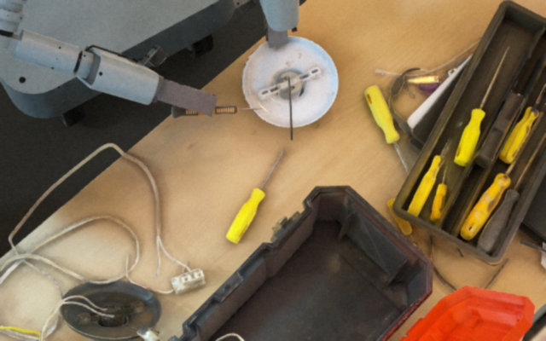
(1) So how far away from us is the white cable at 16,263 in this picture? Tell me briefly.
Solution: Around 1.79 metres.
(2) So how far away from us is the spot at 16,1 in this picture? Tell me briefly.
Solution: Around 1.66 metres.
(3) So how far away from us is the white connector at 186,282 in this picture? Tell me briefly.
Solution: Around 1.78 metres.
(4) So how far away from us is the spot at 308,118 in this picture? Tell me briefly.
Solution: Around 1.85 metres.
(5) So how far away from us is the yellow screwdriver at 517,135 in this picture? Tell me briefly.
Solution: Around 1.84 metres.
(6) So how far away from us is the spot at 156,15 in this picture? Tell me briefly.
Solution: Around 2.36 metres.
